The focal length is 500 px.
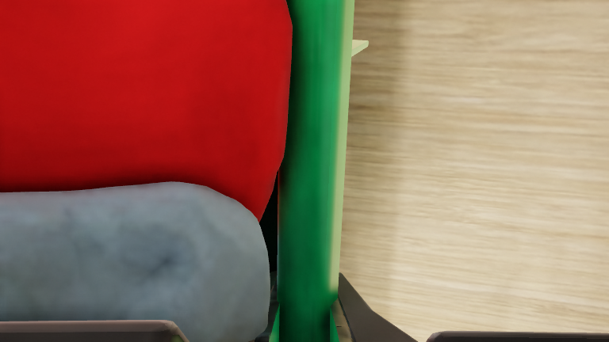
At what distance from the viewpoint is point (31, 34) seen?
2.55 inches

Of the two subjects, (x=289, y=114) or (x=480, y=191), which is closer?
(x=289, y=114)

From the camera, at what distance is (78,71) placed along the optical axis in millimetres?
67

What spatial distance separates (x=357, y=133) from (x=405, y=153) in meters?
0.020

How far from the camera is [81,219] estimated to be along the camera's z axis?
0.205 feet

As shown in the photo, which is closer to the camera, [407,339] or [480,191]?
[407,339]

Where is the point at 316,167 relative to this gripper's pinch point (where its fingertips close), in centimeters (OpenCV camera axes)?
(0.2, -2.8, -4.7)

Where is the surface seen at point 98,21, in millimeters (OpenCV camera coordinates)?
(-29, -21, 70)

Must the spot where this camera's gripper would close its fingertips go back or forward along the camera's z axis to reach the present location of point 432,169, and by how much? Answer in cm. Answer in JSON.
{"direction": "forward", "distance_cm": 5.0}

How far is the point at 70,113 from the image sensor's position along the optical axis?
6.7cm

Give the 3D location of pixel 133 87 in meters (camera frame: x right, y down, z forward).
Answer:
(-0.024, -0.012, 0.070)

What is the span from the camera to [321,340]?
4.38 inches

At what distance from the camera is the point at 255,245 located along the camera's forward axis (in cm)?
8.3

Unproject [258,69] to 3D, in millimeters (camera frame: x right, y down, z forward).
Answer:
(-7, -16, 80)

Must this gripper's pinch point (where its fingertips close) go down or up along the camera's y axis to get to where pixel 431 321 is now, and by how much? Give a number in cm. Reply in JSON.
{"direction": "down", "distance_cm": 3.9}

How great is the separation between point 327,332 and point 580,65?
125mm

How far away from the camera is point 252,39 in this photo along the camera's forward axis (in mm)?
78

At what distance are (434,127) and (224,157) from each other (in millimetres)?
124

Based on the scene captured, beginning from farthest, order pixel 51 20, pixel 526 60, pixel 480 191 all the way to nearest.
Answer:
pixel 480 191 → pixel 526 60 → pixel 51 20

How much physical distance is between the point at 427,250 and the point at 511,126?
0.061m

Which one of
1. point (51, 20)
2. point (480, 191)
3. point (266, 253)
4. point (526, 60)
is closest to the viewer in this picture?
point (51, 20)

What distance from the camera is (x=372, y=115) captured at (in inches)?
7.53

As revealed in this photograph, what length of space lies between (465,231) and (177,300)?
156mm

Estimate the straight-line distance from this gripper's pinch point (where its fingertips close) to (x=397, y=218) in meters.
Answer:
0.073

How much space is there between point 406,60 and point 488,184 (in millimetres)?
57

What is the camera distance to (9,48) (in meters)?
0.063

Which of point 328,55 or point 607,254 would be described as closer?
point 328,55
